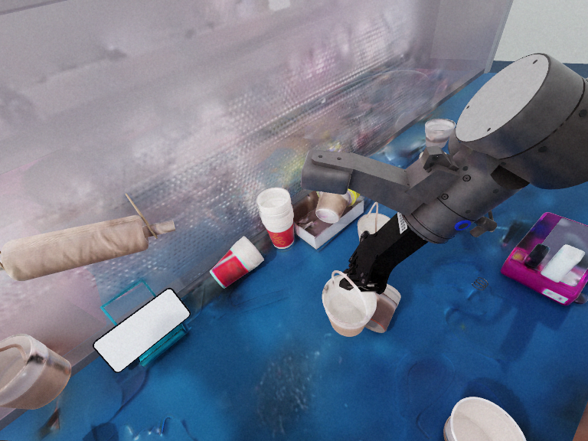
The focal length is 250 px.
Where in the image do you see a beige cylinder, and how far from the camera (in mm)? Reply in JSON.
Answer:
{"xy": [47, 248], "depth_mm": 303}

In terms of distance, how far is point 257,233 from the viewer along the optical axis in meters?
0.642

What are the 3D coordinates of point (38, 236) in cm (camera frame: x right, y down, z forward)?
(-33.0, 2.1, 30.8)

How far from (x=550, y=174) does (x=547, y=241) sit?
0.423 meters

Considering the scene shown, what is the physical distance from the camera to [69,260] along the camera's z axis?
314 millimetres

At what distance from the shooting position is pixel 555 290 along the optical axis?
0.440m

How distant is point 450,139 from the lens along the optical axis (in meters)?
0.247

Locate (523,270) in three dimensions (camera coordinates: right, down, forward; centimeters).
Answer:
(39.8, 8.8, 46.8)

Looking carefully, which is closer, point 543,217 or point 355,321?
point 355,321

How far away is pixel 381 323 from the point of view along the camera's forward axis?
420mm

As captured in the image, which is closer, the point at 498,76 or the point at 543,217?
the point at 498,76

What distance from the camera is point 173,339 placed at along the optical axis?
0.481 meters

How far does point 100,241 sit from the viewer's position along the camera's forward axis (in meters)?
0.326

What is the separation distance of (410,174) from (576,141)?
4.13 inches

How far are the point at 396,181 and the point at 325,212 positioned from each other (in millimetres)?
340

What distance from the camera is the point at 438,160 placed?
8.97 inches

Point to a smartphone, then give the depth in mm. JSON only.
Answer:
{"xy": [166, 308], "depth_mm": 486}

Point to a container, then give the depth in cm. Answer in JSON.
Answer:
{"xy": [347, 314], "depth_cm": 40.1}

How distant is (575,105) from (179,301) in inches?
22.52
